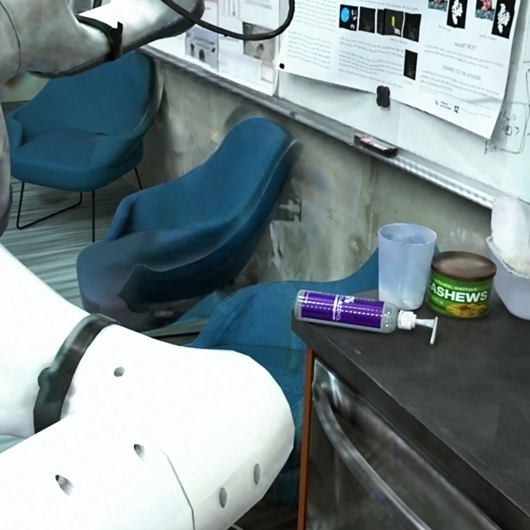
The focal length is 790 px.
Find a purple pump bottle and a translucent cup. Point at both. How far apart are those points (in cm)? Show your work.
Purple pump bottle: pixel (385, 312), depth ≈ 116.4 cm
Translucent cup: pixel (407, 286), depth ≈ 123.1 cm
Offset across the image ≈ 5.8 cm
Depth offset = 123.1 − 116.4 = 6.7 cm
Distance = √(offset across the image² + depth offset²) = √(5.8² + 6.7²) = 8.9 cm
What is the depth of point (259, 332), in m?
2.049
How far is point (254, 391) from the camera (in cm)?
49.0
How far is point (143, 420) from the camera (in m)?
0.435
